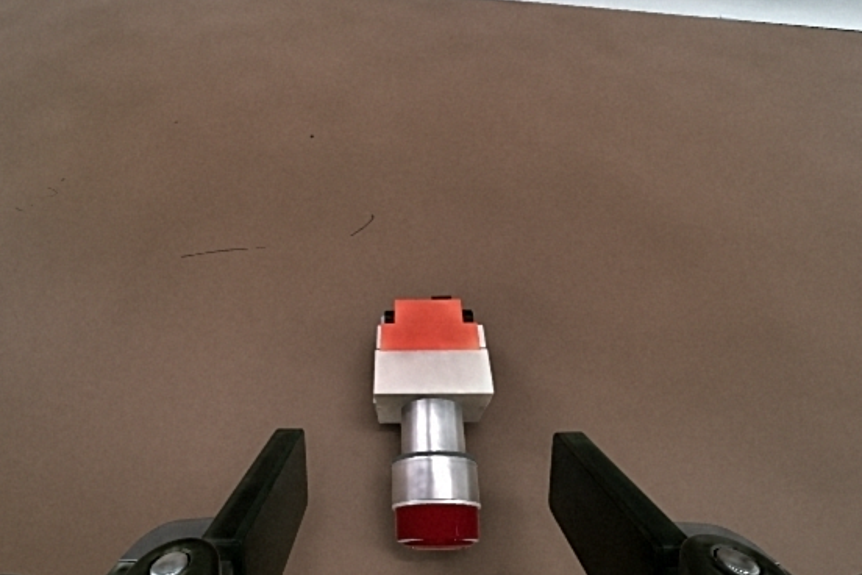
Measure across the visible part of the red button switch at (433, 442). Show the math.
Real size ≈ 7.8 cm
Edges: (433, 296), (433, 549)
Size in pixels = 549 − 296 = 253 px
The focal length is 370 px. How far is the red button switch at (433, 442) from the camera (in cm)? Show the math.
Depth = focal length × real size / size in pixels = 370 × 7.8 / 253 = 11.4 cm
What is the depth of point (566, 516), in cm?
8.5
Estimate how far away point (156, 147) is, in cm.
25.0
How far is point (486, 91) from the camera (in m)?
0.29
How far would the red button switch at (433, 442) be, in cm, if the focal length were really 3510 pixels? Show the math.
Depth = focal length × real size / size in pixels = 3510 × 7.8 / 253 = 108.2 cm
